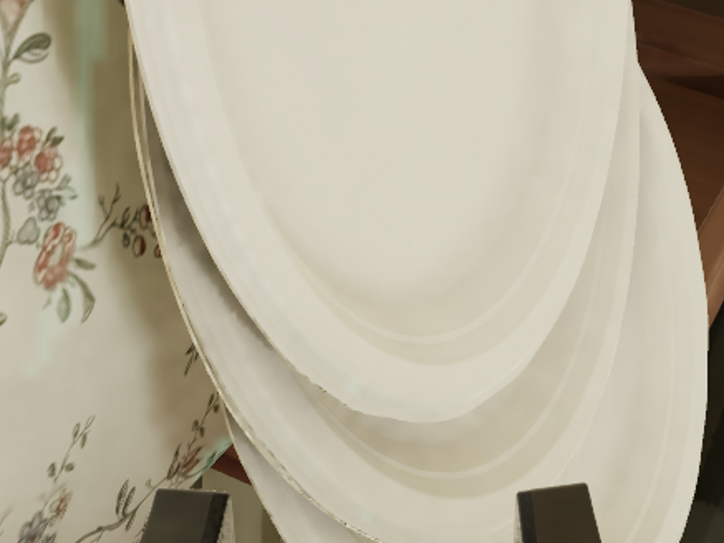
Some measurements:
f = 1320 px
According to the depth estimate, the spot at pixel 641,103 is 49.5 cm from the camera.
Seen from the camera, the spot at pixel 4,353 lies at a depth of 30.2 cm.
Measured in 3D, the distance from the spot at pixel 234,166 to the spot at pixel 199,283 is 3.8 cm.
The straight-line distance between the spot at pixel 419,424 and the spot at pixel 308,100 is 11.4 cm.
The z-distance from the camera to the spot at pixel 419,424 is 38.4 cm.
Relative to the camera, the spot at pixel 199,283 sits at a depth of 28.9 cm.
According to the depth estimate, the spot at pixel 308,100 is 31.3 cm from the camera.
